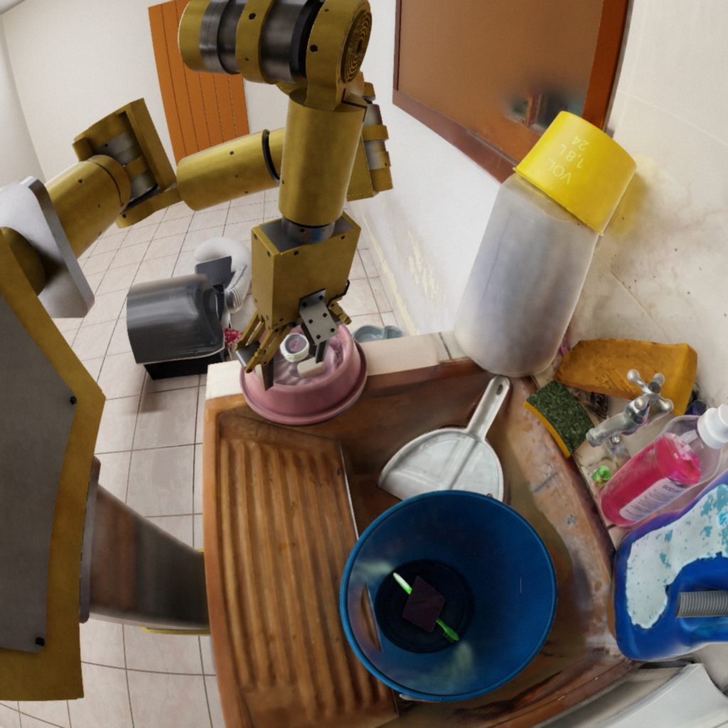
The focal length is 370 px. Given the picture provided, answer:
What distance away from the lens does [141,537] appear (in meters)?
0.36

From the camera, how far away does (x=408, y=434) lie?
0.70m

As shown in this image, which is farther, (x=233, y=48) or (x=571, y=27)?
(x=571, y=27)

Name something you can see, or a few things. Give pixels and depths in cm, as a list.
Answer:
- translucent plastic container (523, 224): 43.0 cm
- grey drain hose (694, 609): 19.8 cm
- white dustpan (405, 476): 74.8 cm
- black boxy container (160, 321): 153.0 cm
- pink soap bottle (694, 462): 28.2 cm

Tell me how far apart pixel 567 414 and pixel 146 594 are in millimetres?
633

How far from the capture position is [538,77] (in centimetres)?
51.0

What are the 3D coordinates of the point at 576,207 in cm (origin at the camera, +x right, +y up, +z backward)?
(26.4, 19.3, -38.5)

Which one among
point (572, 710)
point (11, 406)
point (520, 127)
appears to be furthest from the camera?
point (520, 127)

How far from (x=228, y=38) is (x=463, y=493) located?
1.782ft

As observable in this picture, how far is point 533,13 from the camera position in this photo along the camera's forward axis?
1.427ft

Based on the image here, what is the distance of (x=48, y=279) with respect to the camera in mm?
280

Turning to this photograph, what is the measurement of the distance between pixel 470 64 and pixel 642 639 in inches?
46.14

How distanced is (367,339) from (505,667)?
1.62 metres

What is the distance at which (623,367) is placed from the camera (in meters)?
0.42

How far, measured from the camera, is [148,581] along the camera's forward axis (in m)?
0.35

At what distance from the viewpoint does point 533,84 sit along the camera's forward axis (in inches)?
20.94

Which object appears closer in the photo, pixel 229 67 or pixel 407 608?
pixel 229 67

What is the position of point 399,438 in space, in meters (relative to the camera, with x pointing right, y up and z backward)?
(0.067, -0.142, -0.706)
